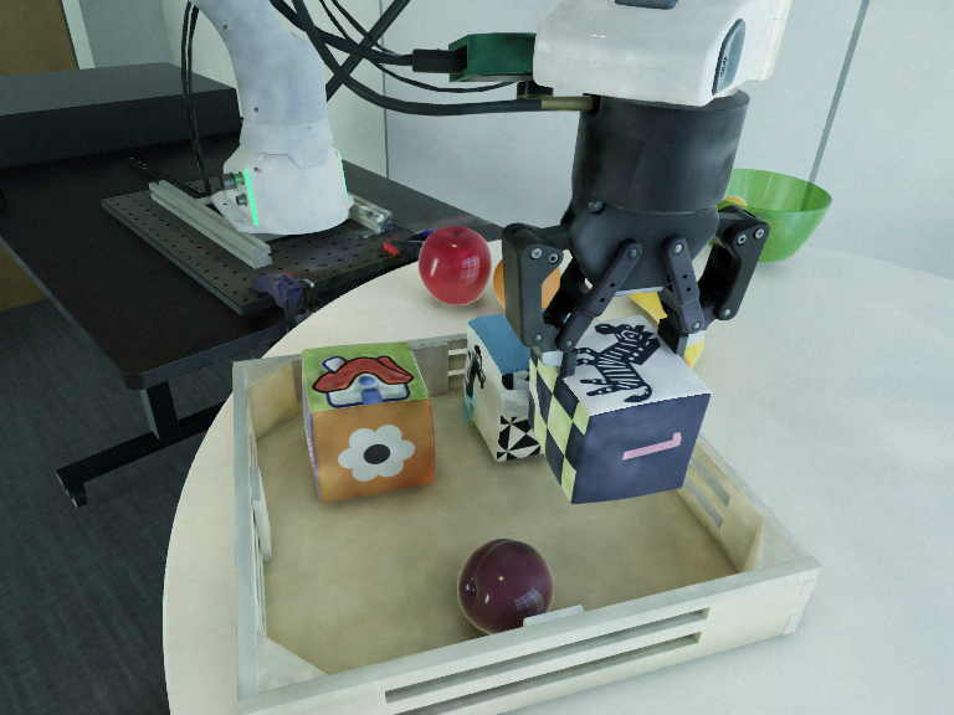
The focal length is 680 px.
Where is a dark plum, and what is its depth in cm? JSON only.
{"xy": [504, 570], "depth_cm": 35.2}
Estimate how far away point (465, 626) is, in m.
0.382
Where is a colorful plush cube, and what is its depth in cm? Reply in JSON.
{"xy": [349, 456], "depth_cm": 43.6}
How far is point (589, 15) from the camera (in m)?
0.242
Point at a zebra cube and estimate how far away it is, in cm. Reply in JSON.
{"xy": [589, 435], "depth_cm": 35.5}
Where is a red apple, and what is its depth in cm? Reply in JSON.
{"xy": [458, 274], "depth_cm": 67.1}
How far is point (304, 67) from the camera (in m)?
0.843
